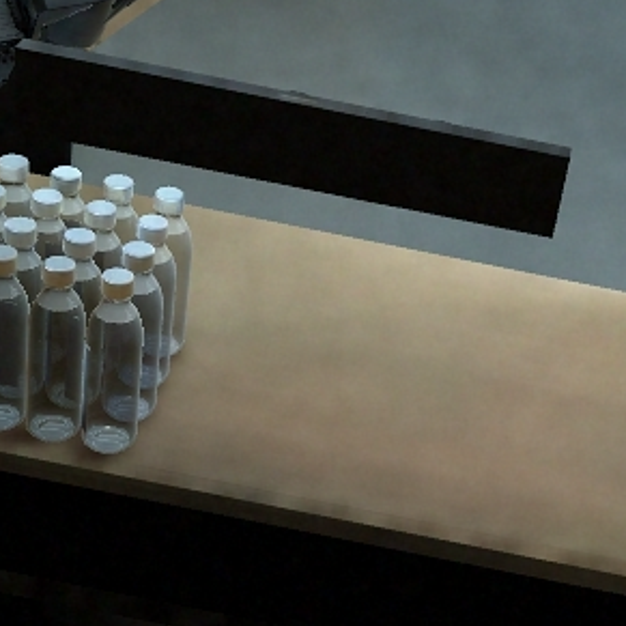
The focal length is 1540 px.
How long is the long black bar @ (261, 117) from one end to the other? 0.50 m
For a two-finger grasp, how wide is the long black bar @ (261, 117)? 0.09 m
